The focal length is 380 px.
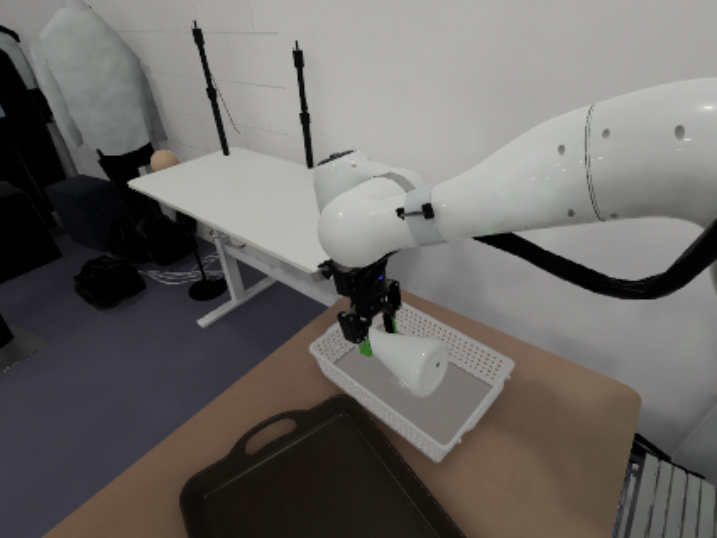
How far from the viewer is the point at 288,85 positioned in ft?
5.436

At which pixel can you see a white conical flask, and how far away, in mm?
(416,367), 606 mm

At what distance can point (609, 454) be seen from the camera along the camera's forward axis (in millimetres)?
572

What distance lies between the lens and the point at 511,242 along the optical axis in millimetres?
419

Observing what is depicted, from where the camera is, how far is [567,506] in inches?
20.21

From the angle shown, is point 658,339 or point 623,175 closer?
point 623,175

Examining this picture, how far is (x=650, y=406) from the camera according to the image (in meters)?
1.332

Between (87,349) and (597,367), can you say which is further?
(87,349)

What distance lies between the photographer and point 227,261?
6.744 feet

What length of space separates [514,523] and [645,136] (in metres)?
0.484

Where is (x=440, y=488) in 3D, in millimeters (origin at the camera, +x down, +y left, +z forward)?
(316, -117, 538)

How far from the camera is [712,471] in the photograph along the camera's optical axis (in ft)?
4.151

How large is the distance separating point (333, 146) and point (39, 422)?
1769mm

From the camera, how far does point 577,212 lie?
35.6 cm

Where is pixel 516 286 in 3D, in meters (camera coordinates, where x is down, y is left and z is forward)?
(0.070, -0.592, 1.434)

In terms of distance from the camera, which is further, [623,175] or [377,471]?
[377,471]

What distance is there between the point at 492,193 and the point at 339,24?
1307 millimetres

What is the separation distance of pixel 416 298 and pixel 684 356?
94.6cm
